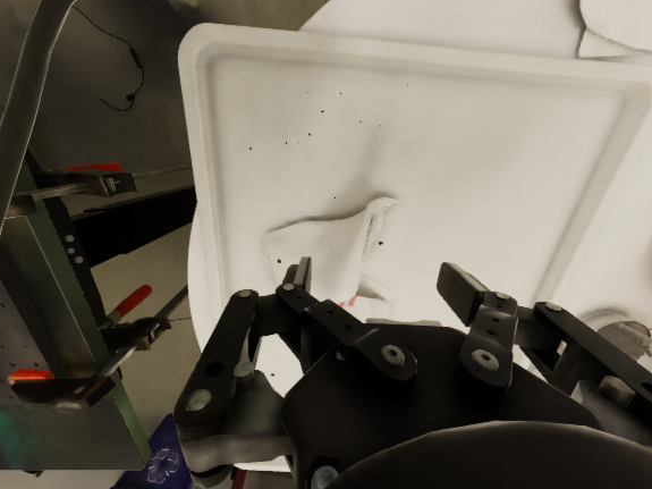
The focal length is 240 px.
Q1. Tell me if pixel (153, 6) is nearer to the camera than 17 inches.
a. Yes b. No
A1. b.

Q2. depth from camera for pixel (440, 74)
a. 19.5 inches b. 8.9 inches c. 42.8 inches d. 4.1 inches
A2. b.

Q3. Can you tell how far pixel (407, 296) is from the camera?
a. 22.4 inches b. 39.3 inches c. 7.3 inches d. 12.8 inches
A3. d.

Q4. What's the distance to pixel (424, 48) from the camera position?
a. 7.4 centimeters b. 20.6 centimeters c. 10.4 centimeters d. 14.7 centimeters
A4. b.

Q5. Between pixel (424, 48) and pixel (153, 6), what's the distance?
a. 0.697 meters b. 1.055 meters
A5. b.

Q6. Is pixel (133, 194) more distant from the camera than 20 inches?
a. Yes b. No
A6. a.

